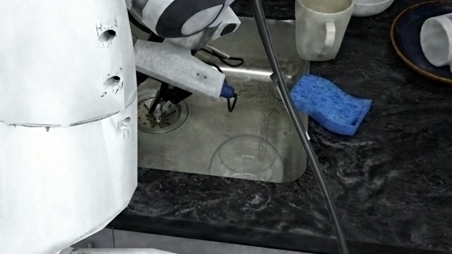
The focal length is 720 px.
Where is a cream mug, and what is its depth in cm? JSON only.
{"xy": [328, 28], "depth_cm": 111.0}
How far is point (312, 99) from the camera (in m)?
1.116
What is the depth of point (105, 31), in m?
0.454
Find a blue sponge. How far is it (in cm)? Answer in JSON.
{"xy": [342, 111], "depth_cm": 109.8}
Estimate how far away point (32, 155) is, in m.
0.456
